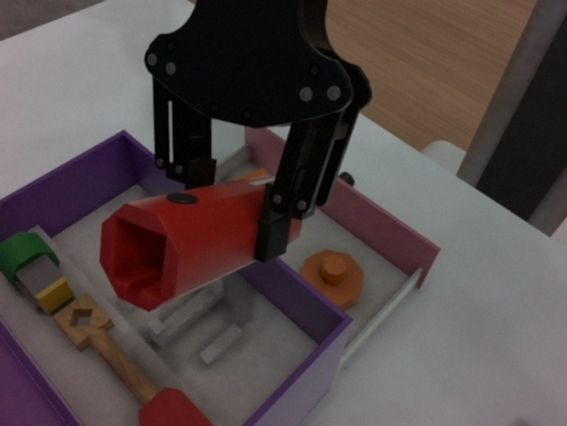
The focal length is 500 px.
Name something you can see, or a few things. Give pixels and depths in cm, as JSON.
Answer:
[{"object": "spatula", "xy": [167, 407], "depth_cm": 26.6}, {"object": "battery", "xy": [34, 274], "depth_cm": 29.7}]

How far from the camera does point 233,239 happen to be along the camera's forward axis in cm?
17.9

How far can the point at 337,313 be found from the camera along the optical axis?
279 mm

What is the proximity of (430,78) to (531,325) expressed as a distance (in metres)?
1.570

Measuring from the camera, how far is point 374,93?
1763 millimetres

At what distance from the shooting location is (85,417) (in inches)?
10.70

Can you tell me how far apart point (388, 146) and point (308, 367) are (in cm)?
33.2

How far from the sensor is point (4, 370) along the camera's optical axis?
8.72 inches

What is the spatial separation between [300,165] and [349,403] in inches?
9.56

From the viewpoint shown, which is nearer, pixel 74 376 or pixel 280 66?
pixel 280 66

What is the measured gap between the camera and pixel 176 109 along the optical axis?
0.201 meters

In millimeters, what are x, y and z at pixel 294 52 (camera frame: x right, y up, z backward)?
(4, 54, -169)

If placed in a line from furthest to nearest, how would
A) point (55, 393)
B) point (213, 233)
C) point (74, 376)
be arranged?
point (74, 376), point (55, 393), point (213, 233)

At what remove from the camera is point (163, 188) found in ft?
1.194

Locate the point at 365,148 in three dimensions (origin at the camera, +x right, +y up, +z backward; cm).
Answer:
(8.8, 7.0, -53.4)

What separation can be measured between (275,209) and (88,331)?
0.543 ft

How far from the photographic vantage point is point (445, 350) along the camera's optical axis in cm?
39.6

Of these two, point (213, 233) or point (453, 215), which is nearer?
point (213, 233)
